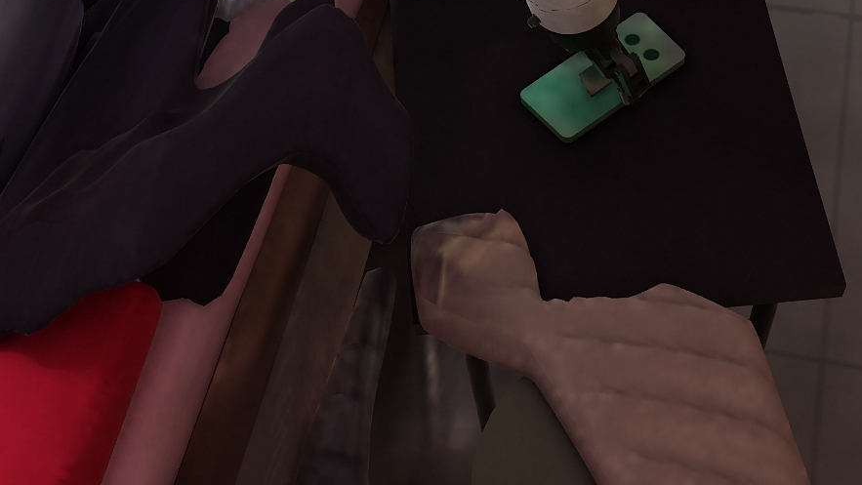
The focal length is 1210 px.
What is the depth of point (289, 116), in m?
0.937
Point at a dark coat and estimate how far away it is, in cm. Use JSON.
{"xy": [116, 194], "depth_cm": 90.3}
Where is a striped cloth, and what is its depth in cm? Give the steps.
Location: (622, 383)
Edges: (414, 287), (801, 457)
Apparent span = sqrt((801 - 414)**2 + (457 - 287)**2) = 423 px
True span ~ 38.6 cm
Depth = focal length * true span / apparent span = 1210 * 38.6 / 423 = 110.4 cm
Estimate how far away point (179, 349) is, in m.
1.068
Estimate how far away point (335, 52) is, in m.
0.955
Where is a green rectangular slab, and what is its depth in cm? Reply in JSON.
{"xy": [567, 104], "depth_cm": 129.2}
